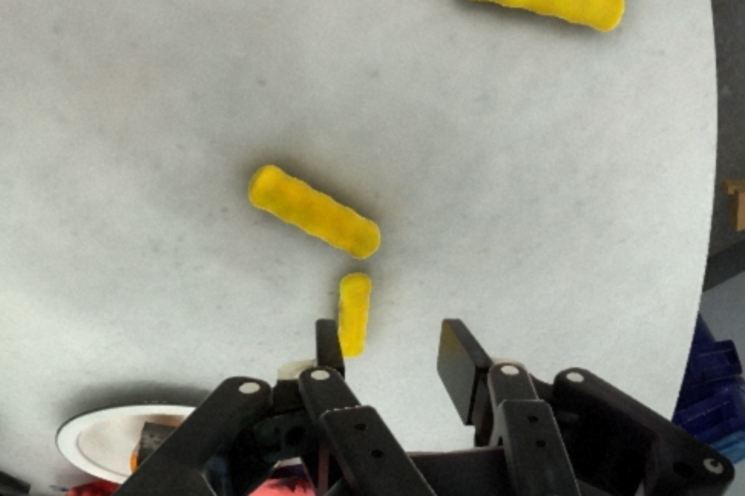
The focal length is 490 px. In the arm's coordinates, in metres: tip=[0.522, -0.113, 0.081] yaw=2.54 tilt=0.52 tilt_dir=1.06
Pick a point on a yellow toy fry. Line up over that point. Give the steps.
Yellow toy fry: pixel (356, 305)
Going straight down, the gripper lands at: (369, 259)
Offset right in the picture ~ -0.005 m
Offset up in the picture ~ -0.016 m
Picture right, in the arm's axes = (cos(yaw), sin(yaw)) = (cos(2.54), sin(2.54)) = (-0.824, 0.566)
Picture up, in the arm's axes = (-sin(yaw), cos(yaw)) = (-0.566, -0.824)
Move = offset right * picture right + offset up * picture up = -0.005 * (-0.824, 0.566) + (-0.016) * (-0.566, -0.824) = (0.013, 0.010) m
New position = tip + move = (0.522, -0.113) + (0.013, 0.010) = (0.535, -0.103) m
Distance to move = sqrt(0.013**2 + 0.010**2) = 0.016 m
Lined up to begin with (within 0.02 m)? 0.016 < 0.02, so yes
